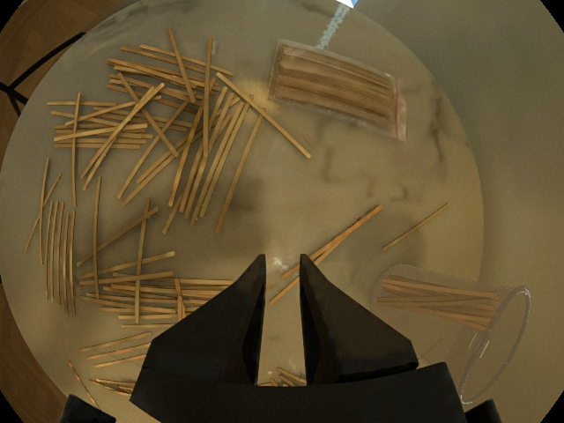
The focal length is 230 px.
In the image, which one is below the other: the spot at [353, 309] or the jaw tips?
The spot at [353, 309].

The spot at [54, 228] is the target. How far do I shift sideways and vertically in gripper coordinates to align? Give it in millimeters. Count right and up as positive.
-268, -22

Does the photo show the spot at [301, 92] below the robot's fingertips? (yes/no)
No.

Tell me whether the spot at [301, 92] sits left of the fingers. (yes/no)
No.

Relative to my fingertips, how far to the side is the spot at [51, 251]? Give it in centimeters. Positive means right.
-27.7

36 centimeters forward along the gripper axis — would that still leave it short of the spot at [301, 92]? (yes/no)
No.

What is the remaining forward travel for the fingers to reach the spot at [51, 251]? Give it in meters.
0.037

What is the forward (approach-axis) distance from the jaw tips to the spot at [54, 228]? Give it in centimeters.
5.1

